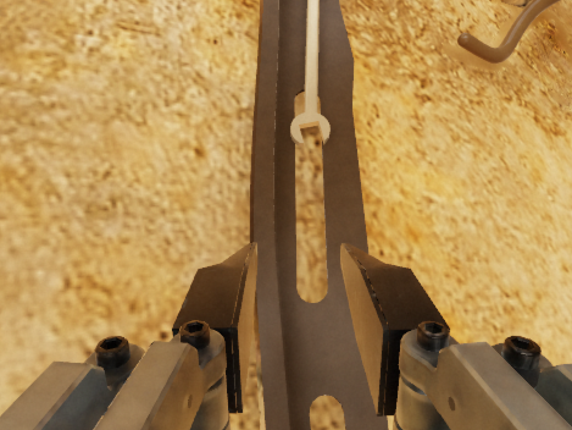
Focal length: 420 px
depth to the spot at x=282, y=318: 20.7 cm
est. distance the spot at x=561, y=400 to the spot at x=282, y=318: 15.8 cm
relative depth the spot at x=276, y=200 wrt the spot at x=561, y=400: 17.6 cm
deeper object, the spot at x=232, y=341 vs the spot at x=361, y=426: The spot at x=361, y=426
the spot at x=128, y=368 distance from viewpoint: 6.6 cm
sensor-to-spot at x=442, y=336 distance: 6.9 cm
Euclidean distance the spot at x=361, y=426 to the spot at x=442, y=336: 14.0 cm
